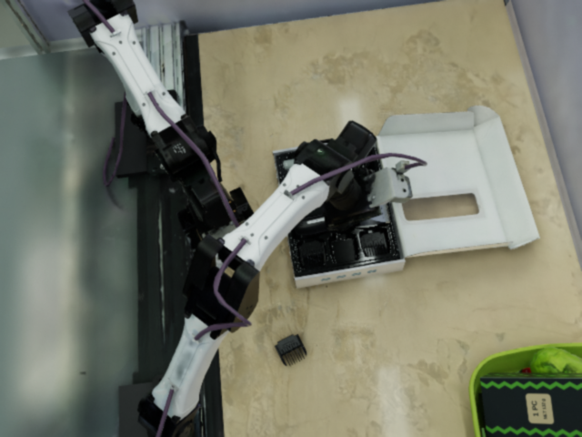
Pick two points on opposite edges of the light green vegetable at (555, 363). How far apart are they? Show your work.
True size ~ 4.5 cm
Edges: (555, 347), (555, 373)
Size in the image = 373 - 347 = 26 px
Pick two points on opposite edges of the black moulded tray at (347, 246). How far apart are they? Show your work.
True size ~ 20.1 cm
Edges: (290, 250), (394, 231)
Size in the image = sqrt((394 - 290)**2 + (250 - 231)**2) = 106 px
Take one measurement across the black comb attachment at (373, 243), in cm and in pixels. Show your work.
True size ~ 4.6 cm
Edges: (362, 246), (386, 241)
Size in the image = sqrt((386 - 362)**2 + (246 - 241)**2) = 25 px
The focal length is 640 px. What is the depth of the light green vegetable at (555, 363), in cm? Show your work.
Depth = focal length * true size / size in the image = 640 * 4.5 / 26 = 110.8 cm
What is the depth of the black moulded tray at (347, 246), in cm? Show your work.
Depth = focal length * true size / size in the image = 640 * 20.1 / 106 = 121.4 cm
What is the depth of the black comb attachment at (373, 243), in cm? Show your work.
Depth = focal length * true size / size in the image = 640 * 4.6 / 25 = 117.8 cm
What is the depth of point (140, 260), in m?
1.27
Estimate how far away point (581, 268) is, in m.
1.22
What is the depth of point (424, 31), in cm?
143.6
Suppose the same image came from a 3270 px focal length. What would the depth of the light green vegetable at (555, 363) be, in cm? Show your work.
Depth = focal length * true size / size in the image = 3270 * 4.5 / 26 = 566.0 cm
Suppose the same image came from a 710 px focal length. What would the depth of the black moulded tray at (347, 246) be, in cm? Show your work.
Depth = focal length * true size / size in the image = 710 * 20.1 / 106 = 134.6 cm
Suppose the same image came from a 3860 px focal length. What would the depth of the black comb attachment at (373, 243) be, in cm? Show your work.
Depth = focal length * true size / size in the image = 3860 * 4.6 / 25 = 710.2 cm
